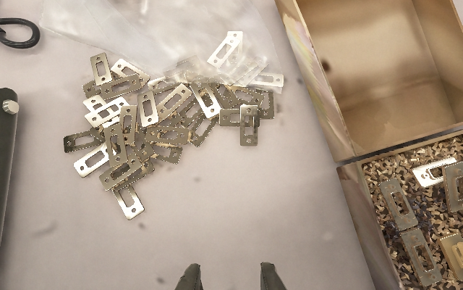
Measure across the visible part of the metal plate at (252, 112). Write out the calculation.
Actual size ≈ 3.8 cm
Edge pixels: (248, 104), (248, 146)
Apparent size = 146 − 104 = 42 px
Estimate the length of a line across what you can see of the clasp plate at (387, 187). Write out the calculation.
Actual size ≈ 1.8 cm
Edge pixels: (387, 209), (406, 199)
Apparent size = √((406 − 387)² + (209 − 199)²) = 21 px
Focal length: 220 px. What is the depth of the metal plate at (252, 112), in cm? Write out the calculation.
Distance from the camera = focal length × actual size / apparent size = 220 × 3.8 / 42 = 19.9 cm
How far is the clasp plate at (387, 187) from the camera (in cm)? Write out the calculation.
Distance from the camera = focal length × actual size / apparent size = 220 × 1.8 / 21 = 18.9 cm
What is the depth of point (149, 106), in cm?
21.3
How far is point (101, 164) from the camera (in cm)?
19.5
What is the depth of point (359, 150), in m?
0.195
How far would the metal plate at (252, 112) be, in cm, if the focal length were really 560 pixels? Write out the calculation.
Distance from the camera = focal length × actual size / apparent size = 560 × 3.8 / 42 = 50.7 cm
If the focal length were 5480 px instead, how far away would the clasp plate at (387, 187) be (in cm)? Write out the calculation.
Distance from the camera = focal length × actual size / apparent size = 5480 × 1.8 / 21 = 469.7 cm
